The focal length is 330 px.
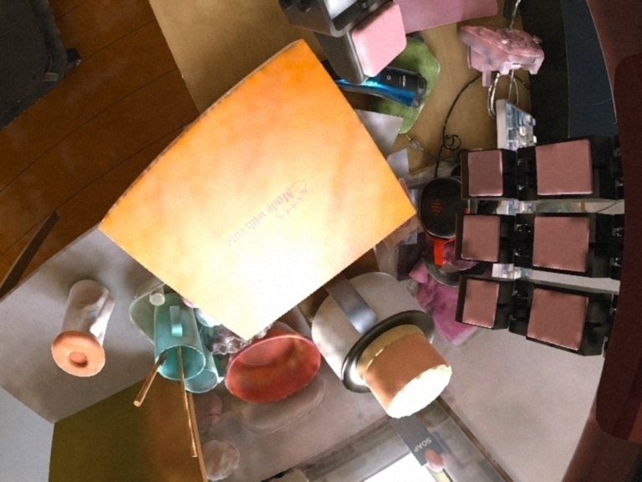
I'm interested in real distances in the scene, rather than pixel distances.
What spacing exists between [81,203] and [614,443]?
4.199 feet

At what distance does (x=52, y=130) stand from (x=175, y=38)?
0.894 m

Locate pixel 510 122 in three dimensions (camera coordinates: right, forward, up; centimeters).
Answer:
(34.5, 50.0, 21.6)

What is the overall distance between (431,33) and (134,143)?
96.0 cm

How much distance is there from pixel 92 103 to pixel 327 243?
971 mm

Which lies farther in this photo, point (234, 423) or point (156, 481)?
point (234, 423)

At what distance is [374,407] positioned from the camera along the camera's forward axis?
21.91 inches

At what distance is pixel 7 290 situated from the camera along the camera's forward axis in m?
0.523

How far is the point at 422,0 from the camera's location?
1.236ft

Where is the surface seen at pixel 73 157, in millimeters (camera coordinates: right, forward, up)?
(-842, 863, 283)

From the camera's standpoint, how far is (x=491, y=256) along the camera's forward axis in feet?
0.500

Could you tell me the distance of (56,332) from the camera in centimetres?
43.4

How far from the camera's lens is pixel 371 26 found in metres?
0.084

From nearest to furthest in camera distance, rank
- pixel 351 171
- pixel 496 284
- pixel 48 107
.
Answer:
pixel 496 284
pixel 351 171
pixel 48 107

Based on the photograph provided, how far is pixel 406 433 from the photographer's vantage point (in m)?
0.516

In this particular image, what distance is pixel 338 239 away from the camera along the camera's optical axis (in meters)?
0.408

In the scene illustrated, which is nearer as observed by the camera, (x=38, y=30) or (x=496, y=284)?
(x=496, y=284)
